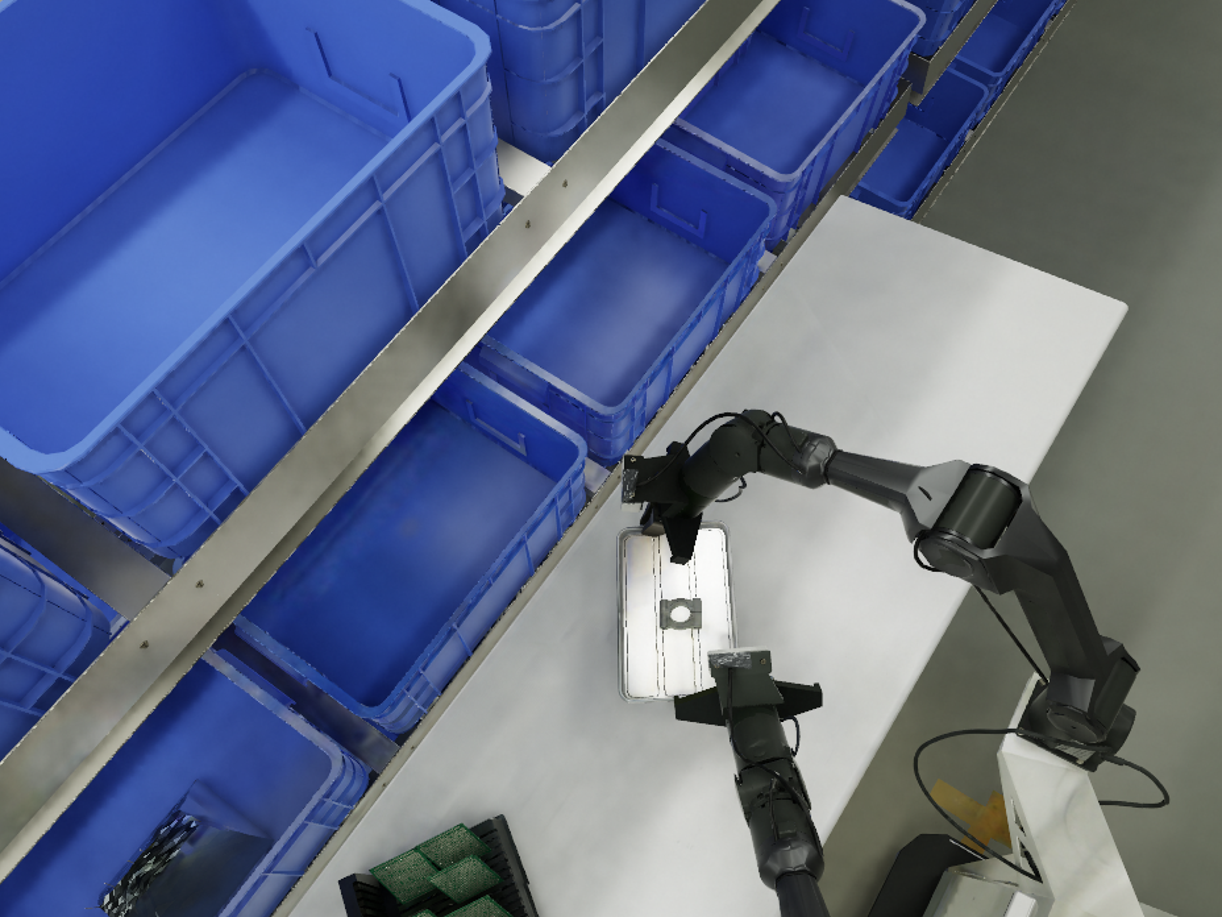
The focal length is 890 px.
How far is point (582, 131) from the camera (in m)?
0.810
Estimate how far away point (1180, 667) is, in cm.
181.6
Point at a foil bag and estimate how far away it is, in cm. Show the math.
Pixel: (203, 828)
Opposite edges: (144, 840), (223, 903)
Apparent span = √((223 − 144)² + (903 − 840)²) = 101 px
Physical span ≈ 11.9 cm
Distance from the camera = focal length × physical span / apparent span = 890 × 11.9 / 101 = 104.9 cm
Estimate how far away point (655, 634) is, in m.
1.098
